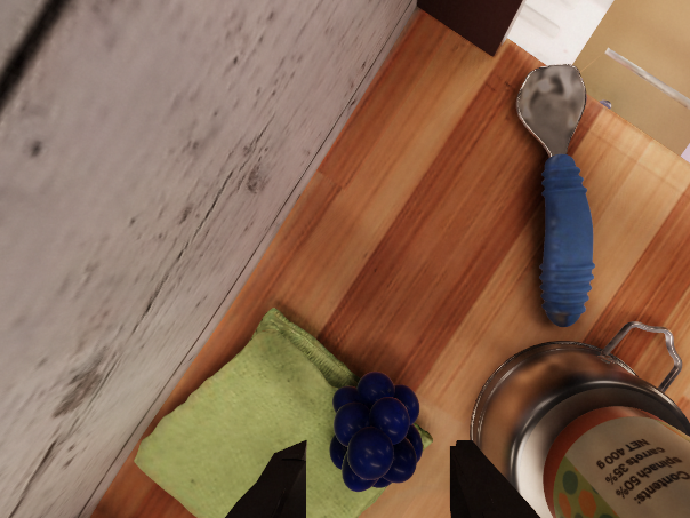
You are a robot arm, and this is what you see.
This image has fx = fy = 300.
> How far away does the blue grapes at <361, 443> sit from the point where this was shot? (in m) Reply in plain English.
The blue grapes at <361, 443> sits 0.115 m from the camera.
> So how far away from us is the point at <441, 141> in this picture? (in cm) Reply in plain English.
From the lens, the point at <441, 141> is about 14.9 cm away.
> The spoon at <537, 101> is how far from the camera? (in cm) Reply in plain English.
Along the camera's viewing axis, the spoon at <537, 101> is 14.1 cm out.
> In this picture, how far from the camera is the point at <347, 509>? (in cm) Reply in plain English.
Relative to the camera, the point at <347, 509> sits at a depth of 14.9 cm.
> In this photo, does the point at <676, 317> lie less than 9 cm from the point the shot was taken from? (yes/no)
no
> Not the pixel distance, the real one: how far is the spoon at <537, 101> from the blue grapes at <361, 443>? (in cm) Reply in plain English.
distance from the spoon at <537, 101> to the blue grapes at <361, 443> is roughly 17.8 cm
